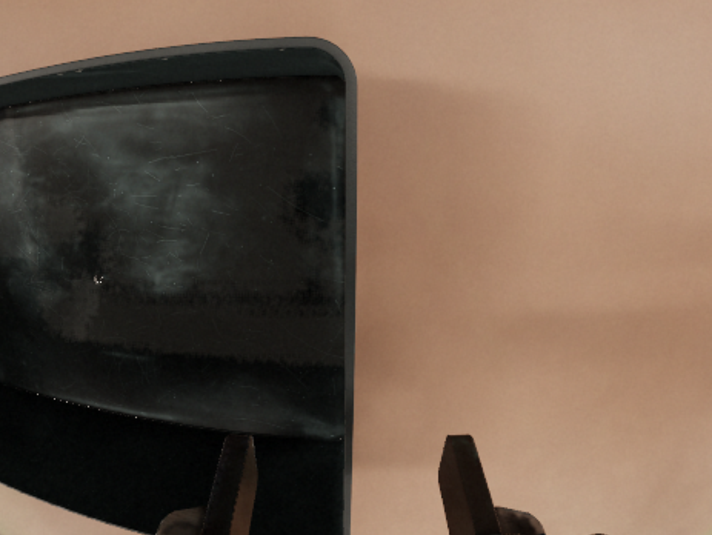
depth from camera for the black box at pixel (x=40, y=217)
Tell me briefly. 22.2 cm, roughly.
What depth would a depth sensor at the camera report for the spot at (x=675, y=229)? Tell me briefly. The spot at (x=675, y=229) sits about 22.0 cm away.
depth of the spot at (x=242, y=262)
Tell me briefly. Close to 23.0 cm.
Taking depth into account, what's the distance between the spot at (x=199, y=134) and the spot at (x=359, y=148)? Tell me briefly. roughly 8.2 cm
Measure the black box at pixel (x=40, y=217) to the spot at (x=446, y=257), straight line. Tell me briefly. roughly 24.7 cm
